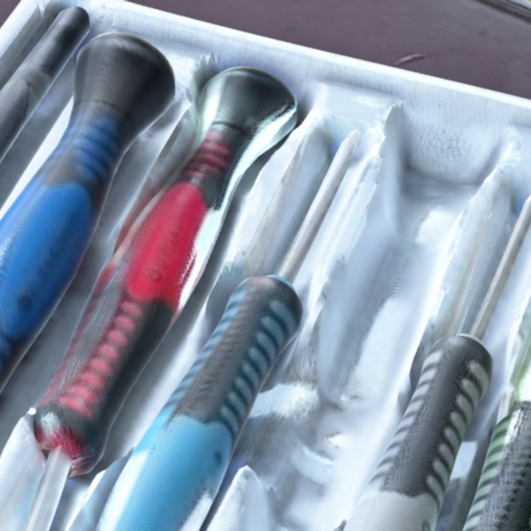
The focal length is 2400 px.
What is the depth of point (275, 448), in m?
0.387
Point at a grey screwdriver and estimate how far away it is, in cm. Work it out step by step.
Pixel: (455, 391)
Edge pixels: (428, 353), (491, 383)
Size in the image = sqrt((491 - 428)^2 + (383 - 353)^2) = 70 px
True size: about 1.1 cm
Distance = focal length * true size / size in the image = 2400 * 1.1 / 70 = 37.7 cm
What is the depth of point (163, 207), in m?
0.418
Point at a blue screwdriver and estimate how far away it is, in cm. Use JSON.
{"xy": [104, 113], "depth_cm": 41.8}
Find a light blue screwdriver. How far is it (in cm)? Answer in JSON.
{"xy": [161, 486], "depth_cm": 36.5}
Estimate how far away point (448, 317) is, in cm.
39.7
